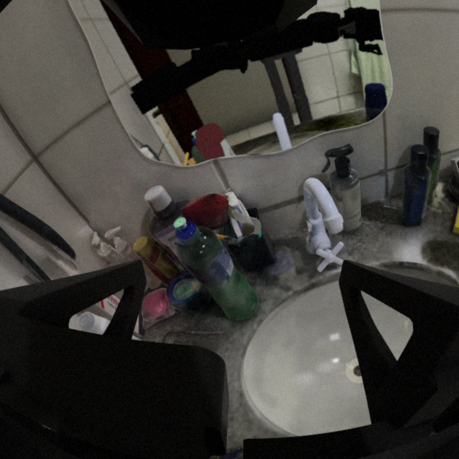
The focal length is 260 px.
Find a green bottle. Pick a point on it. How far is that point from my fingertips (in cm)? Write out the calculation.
Where the fingertips would meet: pixel (241, 273), depth: about 12.3 cm
Green bottle: pixel (213, 254), depth: about 30.8 cm
Forward = object depth - fingertip depth = 30.8 - 12.3 = 18.5 cm
Right of the fingertips: about -3.8 cm
Down from the fingertips: about 1.0 cm
Distance = sqrt(forward^2 + right^2 + down^2) = sqrt(18.5^2 + (-3.8)^2 + 1.0^2) = 18.9 cm
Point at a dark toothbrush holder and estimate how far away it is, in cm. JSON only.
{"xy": [259, 253], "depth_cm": 44.3}
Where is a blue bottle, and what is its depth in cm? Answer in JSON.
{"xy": [415, 218], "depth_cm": 39.3}
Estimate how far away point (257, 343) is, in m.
0.402
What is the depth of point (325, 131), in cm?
36.8
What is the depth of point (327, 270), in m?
0.423
